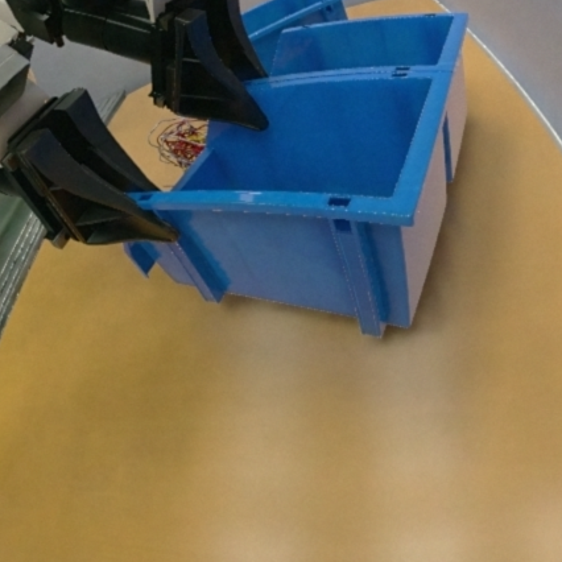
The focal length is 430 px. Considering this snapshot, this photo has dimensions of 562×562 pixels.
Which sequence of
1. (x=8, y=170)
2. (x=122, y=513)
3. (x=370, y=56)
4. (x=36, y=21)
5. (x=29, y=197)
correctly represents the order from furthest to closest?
1. (x=370, y=56)
2. (x=36, y=21)
3. (x=122, y=513)
4. (x=29, y=197)
5. (x=8, y=170)

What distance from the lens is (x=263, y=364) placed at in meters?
0.320

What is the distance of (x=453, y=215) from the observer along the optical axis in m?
0.338

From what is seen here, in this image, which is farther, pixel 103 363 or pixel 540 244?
pixel 103 363

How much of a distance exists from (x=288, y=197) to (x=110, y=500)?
27.1cm

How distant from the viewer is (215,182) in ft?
1.343

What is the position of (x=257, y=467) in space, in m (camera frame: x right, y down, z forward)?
(-0.015, 0.126, 0.269)

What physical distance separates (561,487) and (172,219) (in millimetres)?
301

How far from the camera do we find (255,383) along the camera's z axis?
1.025 feet

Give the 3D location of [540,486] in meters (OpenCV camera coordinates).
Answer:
(0.153, 0.113, 0.195)

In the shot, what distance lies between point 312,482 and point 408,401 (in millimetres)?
81

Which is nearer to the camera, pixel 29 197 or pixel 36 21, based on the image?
pixel 29 197

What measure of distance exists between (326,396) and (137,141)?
595 millimetres

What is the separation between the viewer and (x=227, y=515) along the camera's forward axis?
0.254 meters

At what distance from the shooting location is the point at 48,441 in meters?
0.356

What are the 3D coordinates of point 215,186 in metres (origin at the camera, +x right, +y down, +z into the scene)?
(-0.063, -0.094, 0.410)

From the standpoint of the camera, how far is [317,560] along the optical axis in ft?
0.711

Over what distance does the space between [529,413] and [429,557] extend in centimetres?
10.5

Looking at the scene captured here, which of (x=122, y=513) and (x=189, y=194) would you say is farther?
(x=122, y=513)

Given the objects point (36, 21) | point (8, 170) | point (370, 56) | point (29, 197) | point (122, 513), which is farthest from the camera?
point (370, 56)

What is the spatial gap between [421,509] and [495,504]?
45 mm

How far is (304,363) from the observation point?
308mm

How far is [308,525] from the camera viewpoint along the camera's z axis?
23.3cm
